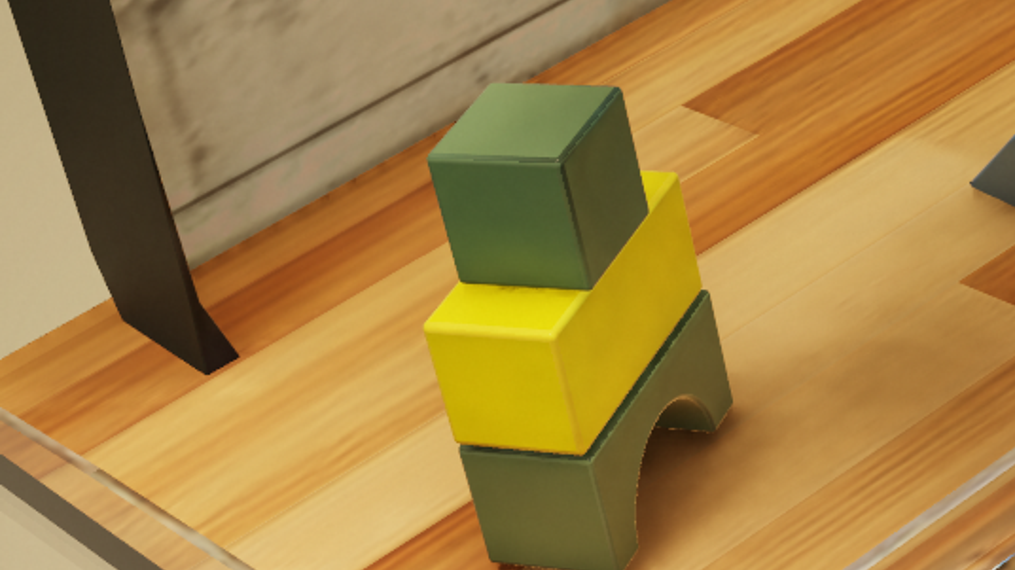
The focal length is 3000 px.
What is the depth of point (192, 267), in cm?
73.3
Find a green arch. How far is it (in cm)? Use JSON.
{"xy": [536, 512], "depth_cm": 58.8}
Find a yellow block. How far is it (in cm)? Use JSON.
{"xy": [508, 377], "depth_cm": 56.9}
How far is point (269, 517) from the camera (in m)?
0.64
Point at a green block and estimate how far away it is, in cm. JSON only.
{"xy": [508, 154], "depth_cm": 55.8}
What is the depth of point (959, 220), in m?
0.68
